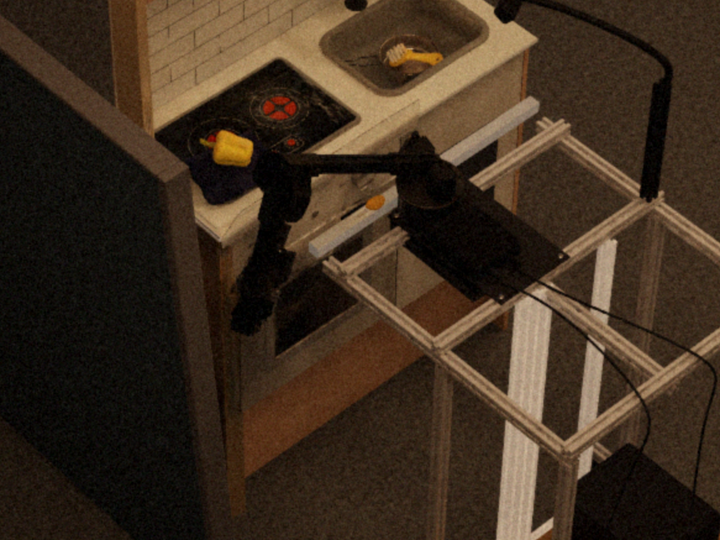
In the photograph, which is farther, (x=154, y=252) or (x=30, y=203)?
(x=30, y=203)

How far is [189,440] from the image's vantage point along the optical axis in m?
4.123

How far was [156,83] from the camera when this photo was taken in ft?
13.968

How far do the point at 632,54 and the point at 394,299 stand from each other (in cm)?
105.6

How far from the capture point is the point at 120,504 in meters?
4.523

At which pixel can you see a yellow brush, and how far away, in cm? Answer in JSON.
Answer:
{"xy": [405, 56], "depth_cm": 443.8}

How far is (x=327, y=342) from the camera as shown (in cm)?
449.6

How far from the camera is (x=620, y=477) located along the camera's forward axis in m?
4.434

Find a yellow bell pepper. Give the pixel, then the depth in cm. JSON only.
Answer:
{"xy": [240, 146], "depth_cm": 414.9}

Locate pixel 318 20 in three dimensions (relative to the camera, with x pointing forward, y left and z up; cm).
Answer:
(443.6, 6.7, 39.6)

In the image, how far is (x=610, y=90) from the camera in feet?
17.492

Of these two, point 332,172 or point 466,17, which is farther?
point 466,17

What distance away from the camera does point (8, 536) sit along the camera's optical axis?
4575mm

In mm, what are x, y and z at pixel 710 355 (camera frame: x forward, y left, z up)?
(3933, -494, -120)

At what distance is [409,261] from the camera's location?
178.74 inches

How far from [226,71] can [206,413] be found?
594 millimetres

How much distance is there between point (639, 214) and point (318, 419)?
843mm

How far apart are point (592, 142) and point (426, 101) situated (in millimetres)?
981

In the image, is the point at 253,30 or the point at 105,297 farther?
the point at 253,30
